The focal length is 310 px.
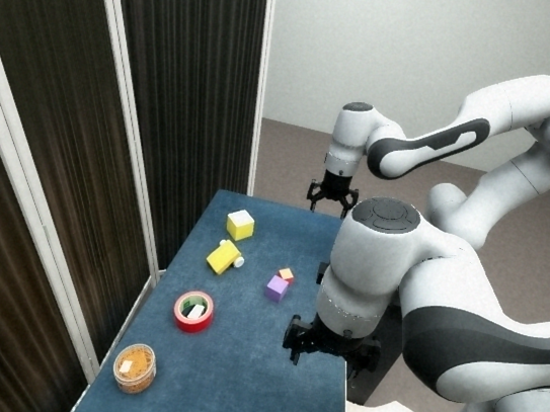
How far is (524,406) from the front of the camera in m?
0.442

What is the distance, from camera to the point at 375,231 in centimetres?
31.2

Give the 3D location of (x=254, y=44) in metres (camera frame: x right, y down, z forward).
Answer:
(-0.071, -0.631, 1.175)

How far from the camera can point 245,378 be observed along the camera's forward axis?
2.611 ft

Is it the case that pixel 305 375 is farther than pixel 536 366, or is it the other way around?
pixel 305 375

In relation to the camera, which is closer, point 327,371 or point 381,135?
point 381,135

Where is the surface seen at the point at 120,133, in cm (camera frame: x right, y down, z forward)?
(-55.5, -27.1, 114.7)

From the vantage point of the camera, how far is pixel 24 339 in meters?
0.899

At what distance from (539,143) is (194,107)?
1.120 m

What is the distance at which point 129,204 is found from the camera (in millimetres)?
1323

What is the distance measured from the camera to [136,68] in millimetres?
1083

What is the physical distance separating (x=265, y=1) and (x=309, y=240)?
2.961 feet

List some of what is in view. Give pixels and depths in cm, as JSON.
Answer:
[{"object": "red tape roll", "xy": [203, 297], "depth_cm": 90.6}]

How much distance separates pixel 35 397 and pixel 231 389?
26.65 inches

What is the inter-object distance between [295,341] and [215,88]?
1030mm

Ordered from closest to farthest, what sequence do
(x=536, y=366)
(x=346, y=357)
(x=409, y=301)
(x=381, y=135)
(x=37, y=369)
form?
(x=536, y=366)
(x=409, y=301)
(x=346, y=357)
(x=381, y=135)
(x=37, y=369)

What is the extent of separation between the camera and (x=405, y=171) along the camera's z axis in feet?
2.204

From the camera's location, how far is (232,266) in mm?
1066
